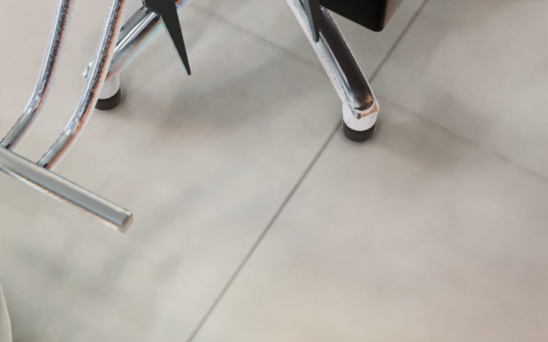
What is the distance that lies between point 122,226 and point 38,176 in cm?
11.1

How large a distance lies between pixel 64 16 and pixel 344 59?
0.393 metres

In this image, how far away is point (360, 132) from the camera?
5.692 feet

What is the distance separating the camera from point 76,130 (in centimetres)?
149.2

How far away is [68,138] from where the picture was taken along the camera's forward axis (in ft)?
4.883

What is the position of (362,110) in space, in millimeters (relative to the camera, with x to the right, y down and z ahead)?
(110, -76, 1697)

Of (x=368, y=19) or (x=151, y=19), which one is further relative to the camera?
(x=151, y=19)

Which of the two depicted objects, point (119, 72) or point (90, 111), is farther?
point (119, 72)

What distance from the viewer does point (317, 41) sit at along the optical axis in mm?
607

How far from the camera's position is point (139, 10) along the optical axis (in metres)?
1.740

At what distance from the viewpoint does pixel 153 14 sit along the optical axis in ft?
5.686

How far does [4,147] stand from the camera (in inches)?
57.92

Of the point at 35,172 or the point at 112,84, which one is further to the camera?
the point at 112,84

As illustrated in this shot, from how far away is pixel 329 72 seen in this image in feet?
5.617

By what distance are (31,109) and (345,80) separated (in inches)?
16.15

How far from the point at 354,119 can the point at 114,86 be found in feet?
1.017

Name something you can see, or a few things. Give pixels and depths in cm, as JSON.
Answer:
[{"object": "salon chair", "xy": [118, 43], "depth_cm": 172.8}]

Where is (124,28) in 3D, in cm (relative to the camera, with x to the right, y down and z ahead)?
(-19.0, -18.2, 173.5)
